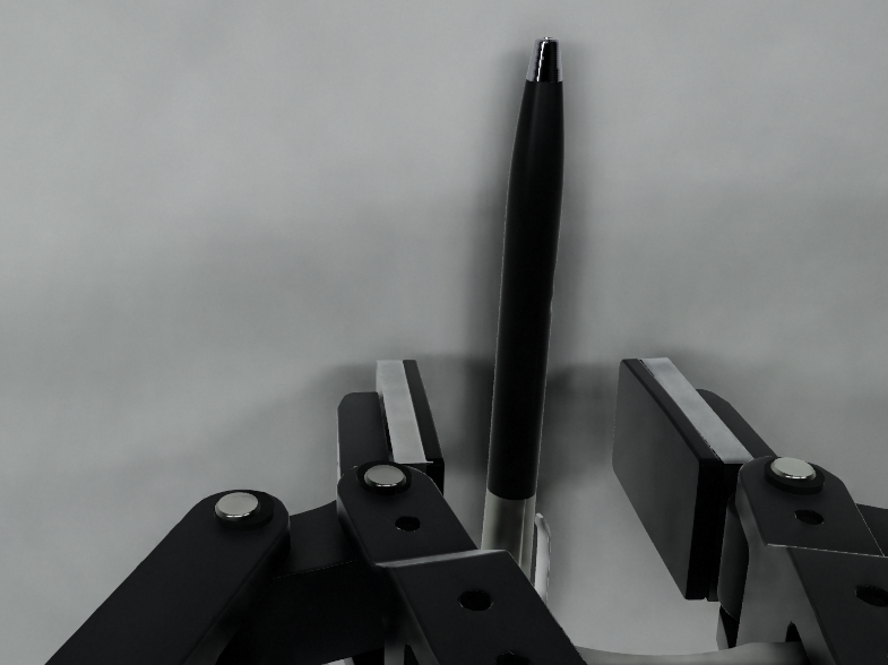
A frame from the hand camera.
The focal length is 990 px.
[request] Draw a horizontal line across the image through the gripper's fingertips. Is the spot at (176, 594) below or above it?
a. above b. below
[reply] b.
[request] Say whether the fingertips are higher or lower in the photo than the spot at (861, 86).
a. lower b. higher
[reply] a.
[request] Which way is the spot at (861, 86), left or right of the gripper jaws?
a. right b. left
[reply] a.
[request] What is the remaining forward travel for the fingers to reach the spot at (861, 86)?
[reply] 0.005 metres.
